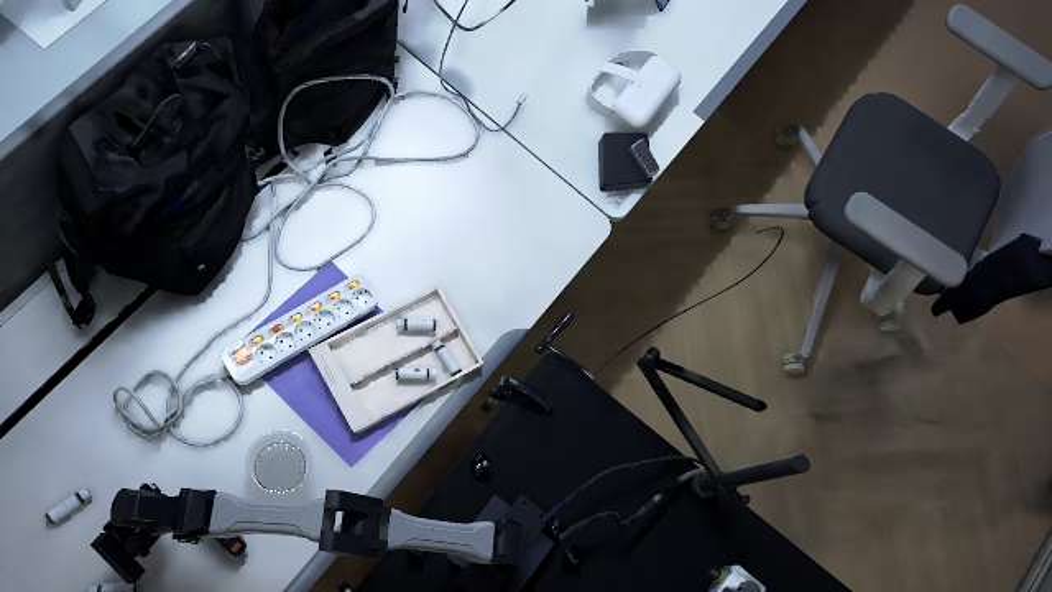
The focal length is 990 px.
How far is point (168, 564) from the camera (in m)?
1.76
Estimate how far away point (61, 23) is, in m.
2.01
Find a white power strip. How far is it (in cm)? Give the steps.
Pixel: (349, 298)
Endpoints: (213, 379), (371, 286)
Apparent size = √((371 - 213)² + (379 - 286)²) = 183 px
Real size ≈ 34.1 cm
Distance from the camera = focal length × real size / apparent size = 990 × 34.1 / 183 = 184.5 cm
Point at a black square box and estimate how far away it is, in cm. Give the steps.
Pixel: (612, 170)
Endpoints: (625, 131), (625, 190)
Apparent size = 190 - 131 = 59 px
Real size ≈ 13.1 cm
Distance from the camera = focal length × real size / apparent size = 990 × 13.1 / 59 = 219.8 cm
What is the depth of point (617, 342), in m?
2.83
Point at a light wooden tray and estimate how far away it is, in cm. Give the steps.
Pixel: (373, 390)
Endpoints: (332, 392), (459, 324)
Apparent size = √((459 - 332)² + (392 - 324)²) = 144 px
Real size ≈ 28.2 cm
Distance from the camera = focal length × real size / apparent size = 990 × 28.2 / 144 = 193.9 cm
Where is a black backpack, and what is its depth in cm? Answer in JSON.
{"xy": [133, 158], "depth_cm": 158.6}
